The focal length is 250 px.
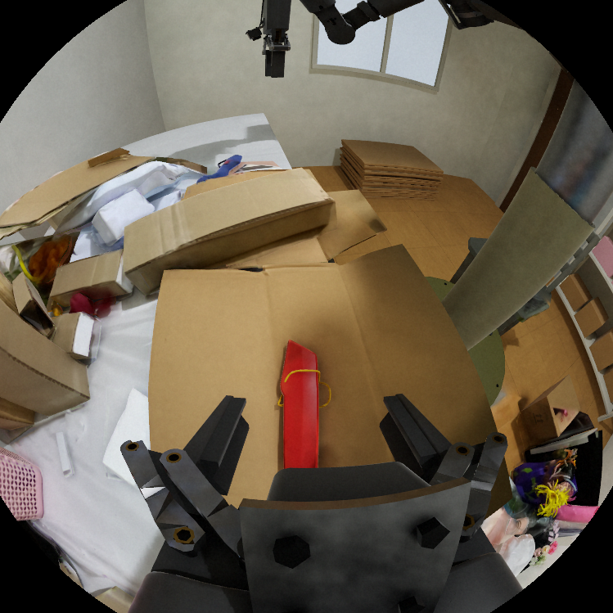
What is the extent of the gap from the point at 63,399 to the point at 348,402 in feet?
1.038

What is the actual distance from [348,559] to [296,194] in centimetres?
32.9

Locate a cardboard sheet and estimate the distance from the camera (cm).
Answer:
(70,183), 24.4 cm

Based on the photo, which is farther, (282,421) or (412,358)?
(412,358)

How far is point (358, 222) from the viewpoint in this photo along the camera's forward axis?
335 millimetres

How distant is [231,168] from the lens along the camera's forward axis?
16.51 inches

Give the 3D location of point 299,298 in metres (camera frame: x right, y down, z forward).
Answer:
(-0.007, -0.008, 0.249)

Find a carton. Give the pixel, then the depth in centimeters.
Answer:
(563, 404), 65.3 centimeters

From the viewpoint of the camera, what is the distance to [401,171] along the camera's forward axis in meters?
1.587

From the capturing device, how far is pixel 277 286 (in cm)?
25.4

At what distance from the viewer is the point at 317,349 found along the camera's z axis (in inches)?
8.70

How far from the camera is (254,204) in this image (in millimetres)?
279

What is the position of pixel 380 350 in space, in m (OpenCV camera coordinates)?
(0.071, 0.042, 0.225)

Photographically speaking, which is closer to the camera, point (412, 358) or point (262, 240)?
point (412, 358)

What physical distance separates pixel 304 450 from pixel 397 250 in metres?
0.261

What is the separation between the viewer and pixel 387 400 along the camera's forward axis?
124mm

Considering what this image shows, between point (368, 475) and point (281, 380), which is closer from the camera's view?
point (368, 475)

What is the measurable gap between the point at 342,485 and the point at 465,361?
25.3 centimetres

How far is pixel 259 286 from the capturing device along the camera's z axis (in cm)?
25.1

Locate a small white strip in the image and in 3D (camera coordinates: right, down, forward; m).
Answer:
(63, 445), at (-0.288, 0.164, 0.152)
